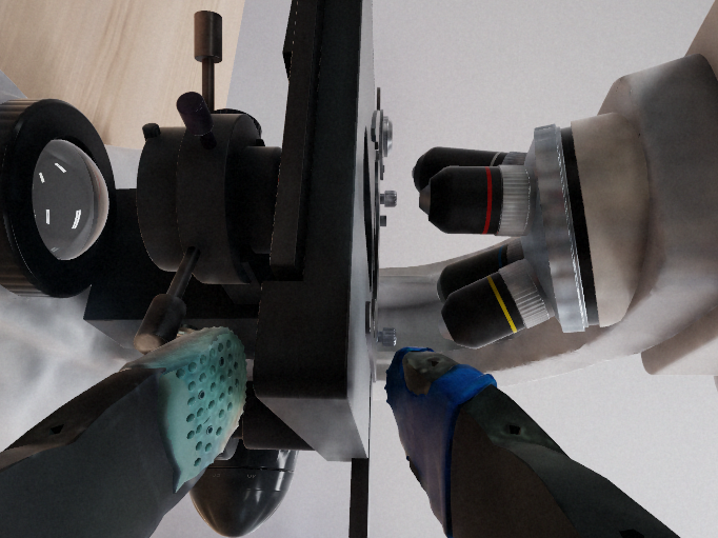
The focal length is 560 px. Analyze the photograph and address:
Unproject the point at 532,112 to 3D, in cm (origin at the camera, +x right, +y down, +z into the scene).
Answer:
(32.9, -29.8, 106.8)

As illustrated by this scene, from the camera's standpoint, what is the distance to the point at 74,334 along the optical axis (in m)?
0.223

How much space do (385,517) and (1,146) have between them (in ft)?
4.261

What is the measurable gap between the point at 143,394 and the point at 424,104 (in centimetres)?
105.1

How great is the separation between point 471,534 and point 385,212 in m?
1.051

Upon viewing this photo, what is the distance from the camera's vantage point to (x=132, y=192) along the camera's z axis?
22.5 centimetres

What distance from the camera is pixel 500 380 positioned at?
26.0 centimetres

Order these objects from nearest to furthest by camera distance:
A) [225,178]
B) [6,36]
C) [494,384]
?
1. [494,384]
2. [225,178]
3. [6,36]

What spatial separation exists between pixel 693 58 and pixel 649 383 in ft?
3.883

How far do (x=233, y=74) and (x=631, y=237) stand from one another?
3.445ft

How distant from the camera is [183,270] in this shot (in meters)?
0.152

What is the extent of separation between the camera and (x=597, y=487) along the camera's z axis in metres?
0.062

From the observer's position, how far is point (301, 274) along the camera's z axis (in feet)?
0.368

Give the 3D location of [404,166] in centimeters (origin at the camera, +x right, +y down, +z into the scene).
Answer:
(9.0, -20.1, 110.6)

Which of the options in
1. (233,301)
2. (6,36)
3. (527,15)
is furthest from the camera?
(527,15)

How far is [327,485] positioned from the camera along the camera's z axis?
1.284 metres

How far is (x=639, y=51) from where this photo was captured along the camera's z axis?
1032mm

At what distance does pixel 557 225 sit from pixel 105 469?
0.411 feet

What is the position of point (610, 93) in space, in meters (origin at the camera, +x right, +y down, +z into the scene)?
(0.079, -0.055, 0.176)

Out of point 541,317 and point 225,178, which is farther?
point 541,317

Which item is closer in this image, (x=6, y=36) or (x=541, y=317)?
(x=541, y=317)

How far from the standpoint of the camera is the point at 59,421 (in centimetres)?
8.4
